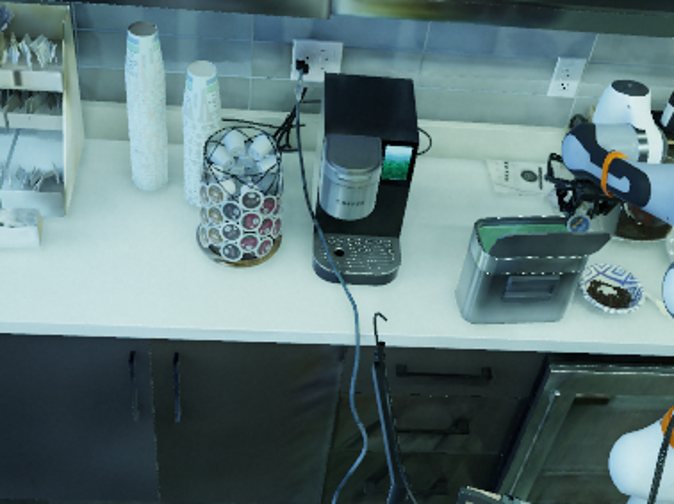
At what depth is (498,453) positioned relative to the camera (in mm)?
2404

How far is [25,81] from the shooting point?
2048 mm

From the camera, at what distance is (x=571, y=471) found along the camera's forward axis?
2.395m

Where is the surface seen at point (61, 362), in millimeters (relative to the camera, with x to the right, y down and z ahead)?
(-603, 242, 2069)

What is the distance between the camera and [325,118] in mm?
1989

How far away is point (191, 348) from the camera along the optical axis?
6.723 feet

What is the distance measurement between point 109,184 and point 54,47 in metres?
0.358

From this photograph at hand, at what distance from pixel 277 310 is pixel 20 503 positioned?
107.9cm

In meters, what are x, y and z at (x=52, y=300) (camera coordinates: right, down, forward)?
(-0.601, 0.102, 1.996)

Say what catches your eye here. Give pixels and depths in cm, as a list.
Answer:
- steel bin (537, 273): 196.2 cm
- cabinet door (287, 392): 218.2 cm
- coffee pod carousel (241, 214): 197.6 cm
- drawer (421, 417): 227.5 cm
- coffee maker (368, 184): 190.2 cm

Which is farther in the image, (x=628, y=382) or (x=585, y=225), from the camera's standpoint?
(x=628, y=382)

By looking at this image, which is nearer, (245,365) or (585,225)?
(585,225)

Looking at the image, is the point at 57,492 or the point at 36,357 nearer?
the point at 36,357

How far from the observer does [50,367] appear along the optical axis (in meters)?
2.082

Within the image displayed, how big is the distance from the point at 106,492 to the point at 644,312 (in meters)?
1.429

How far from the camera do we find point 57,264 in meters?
2.065

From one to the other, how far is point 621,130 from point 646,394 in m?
0.755

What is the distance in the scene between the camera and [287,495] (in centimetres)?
252.2
